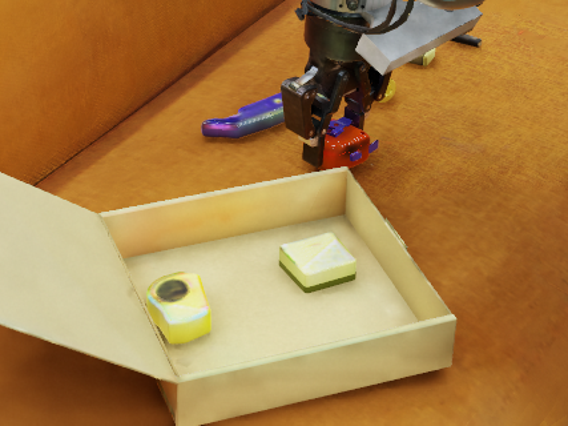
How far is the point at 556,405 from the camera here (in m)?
1.464

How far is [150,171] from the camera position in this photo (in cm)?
166.4

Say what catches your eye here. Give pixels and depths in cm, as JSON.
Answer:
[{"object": "pale yellow-green block", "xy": [303, 261], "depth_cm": 148.9}, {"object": "blue utility knife", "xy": [237, 128], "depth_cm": 169.7}, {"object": "yellow tape measure", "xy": [169, 310], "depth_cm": 142.2}]

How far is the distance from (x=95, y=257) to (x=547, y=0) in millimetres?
773

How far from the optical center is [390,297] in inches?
58.41

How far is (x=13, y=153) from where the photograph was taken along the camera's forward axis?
5.296 feet

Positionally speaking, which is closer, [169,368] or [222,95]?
[169,368]

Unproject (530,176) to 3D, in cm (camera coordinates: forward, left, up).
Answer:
(165.9, -24.3, 3.6)

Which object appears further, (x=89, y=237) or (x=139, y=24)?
(x=139, y=24)

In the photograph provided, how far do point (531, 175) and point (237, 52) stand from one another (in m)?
0.391

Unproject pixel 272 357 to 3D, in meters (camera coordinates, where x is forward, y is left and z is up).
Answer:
(1.335, 0.009, -0.114)

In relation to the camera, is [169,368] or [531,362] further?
[531,362]

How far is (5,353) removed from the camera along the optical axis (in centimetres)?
142.2

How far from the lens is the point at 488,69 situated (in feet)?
6.002

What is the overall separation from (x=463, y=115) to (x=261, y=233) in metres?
0.305

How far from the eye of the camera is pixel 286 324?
145.1cm

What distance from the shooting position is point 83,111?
169.1 centimetres

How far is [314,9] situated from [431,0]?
0.135 metres
